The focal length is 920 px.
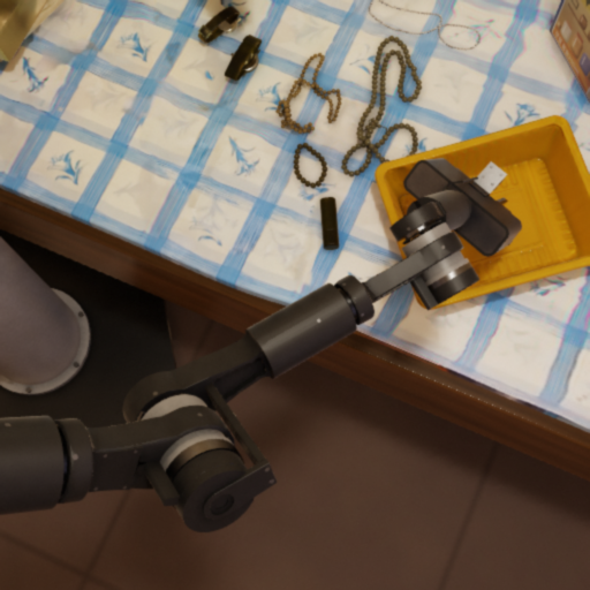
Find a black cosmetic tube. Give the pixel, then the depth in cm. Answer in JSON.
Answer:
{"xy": [331, 218], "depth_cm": 129.5}

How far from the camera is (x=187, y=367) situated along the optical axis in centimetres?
94.0

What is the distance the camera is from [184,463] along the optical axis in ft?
2.74

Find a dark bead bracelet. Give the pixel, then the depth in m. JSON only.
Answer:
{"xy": [300, 145], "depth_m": 1.346}

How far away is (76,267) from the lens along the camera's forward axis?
1.83m

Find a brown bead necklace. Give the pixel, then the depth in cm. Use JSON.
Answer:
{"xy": [284, 101], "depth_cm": 134.8}

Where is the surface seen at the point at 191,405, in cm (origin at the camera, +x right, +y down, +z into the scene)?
(-10.0, 10.6, 89.3)

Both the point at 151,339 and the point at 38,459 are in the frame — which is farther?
the point at 151,339

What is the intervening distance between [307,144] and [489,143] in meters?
0.26

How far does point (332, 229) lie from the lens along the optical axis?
1.29 m

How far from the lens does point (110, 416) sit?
173.9 cm

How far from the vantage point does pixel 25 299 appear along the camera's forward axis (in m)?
1.47

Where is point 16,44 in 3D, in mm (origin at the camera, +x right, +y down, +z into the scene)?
(-409, -369, 1360)

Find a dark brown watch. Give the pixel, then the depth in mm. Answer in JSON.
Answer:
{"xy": [228, 23], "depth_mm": 1413}

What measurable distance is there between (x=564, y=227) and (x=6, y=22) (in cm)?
84.4

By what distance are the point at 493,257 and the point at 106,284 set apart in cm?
83.8

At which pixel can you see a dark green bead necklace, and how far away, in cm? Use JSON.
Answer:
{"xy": [346, 157], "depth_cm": 133.8}

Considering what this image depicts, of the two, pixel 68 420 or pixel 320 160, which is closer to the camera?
pixel 68 420

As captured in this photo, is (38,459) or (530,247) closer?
(38,459)

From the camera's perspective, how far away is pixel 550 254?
1.28 metres

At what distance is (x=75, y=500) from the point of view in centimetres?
81.1

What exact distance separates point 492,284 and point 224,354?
16.89 inches

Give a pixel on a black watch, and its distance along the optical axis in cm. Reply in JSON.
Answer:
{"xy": [244, 65], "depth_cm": 139.1}
